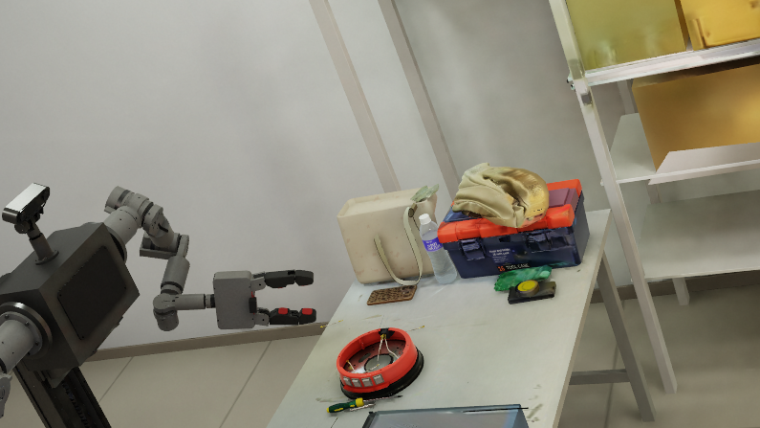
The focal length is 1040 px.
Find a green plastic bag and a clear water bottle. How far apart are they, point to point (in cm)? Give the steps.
Green plastic bag: pixel (506, 282), depth ~ 296.3 cm
Clear water bottle: pixel (428, 236), depth ~ 306.9 cm
Difference across the image ~ 24.2 cm
Depth difference = 306.9 - 296.3 = 10.6 cm
Distance = sqrt(difference across the image**2 + depth difference**2) = sqrt(24.2**2 + 10.6**2) = 26.4 cm
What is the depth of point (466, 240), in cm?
301.8
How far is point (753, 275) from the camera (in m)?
3.795
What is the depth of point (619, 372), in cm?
334.8
